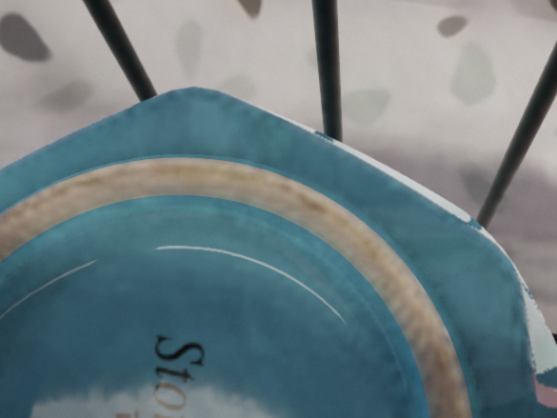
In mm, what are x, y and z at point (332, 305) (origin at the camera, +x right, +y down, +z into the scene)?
(4, 8, 79)

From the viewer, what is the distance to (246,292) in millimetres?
81

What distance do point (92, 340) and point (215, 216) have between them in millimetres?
14

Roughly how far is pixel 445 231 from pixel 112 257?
0.028 metres

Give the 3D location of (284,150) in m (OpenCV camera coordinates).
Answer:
(0.000, -0.005, 0.083)

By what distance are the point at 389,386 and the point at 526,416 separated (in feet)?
0.037

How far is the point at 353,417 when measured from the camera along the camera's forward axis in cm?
7.7

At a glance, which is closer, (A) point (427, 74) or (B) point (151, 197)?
(B) point (151, 197)

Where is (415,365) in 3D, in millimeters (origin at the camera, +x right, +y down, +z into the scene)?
(11, 12, 75)

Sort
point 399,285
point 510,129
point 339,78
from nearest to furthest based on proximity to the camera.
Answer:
point 399,285 → point 339,78 → point 510,129

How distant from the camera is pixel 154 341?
0.081m

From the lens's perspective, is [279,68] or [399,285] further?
[279,68]

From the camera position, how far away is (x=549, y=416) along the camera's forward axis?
84 mm

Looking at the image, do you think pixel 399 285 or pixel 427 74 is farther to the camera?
pixel 427 74

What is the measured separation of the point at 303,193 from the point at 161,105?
0.053ft

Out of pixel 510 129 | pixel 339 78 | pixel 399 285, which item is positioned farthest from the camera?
pixel 510 129

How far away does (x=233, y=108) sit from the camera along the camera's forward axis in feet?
0.279

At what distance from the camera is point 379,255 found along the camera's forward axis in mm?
76

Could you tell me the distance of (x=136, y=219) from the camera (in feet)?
0.265

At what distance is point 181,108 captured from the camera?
85 millimetres

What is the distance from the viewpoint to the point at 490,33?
23.4cm

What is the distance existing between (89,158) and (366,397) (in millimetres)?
31
